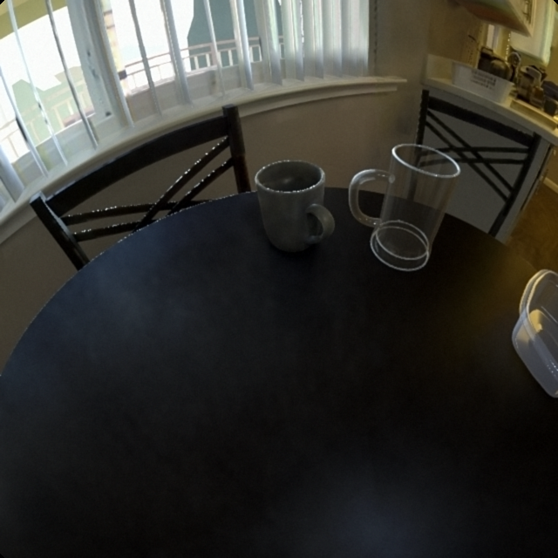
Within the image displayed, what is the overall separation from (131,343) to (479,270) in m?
0.516

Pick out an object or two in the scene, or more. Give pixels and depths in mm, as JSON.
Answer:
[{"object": "gray mug", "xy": [282, 200], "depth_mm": 306}, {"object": "clear glass mug", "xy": [420, 211], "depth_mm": 279}, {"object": "chair", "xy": [95, 184], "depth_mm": 437}]

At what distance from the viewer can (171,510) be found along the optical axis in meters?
0.181

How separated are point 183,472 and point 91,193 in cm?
52.1

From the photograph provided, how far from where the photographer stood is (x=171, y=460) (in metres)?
0.216

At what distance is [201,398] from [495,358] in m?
0.358

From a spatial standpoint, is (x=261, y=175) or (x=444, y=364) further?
(x=261, y=175)

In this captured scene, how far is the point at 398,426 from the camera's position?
226 millimetres

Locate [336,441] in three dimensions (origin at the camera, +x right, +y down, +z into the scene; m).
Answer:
(0.055, 0.158, 0.225)

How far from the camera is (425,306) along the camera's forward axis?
314 mm

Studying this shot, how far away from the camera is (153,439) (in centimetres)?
22.9

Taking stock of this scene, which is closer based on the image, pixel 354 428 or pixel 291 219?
pixel 354 428

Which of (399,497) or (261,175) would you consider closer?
(399,497)

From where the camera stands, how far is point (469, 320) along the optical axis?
293 mm

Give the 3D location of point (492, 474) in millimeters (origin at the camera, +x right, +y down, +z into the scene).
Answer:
(229, 210, 169)

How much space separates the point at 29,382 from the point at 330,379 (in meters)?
0.434

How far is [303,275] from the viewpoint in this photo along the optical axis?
359 mm

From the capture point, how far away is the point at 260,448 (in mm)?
226
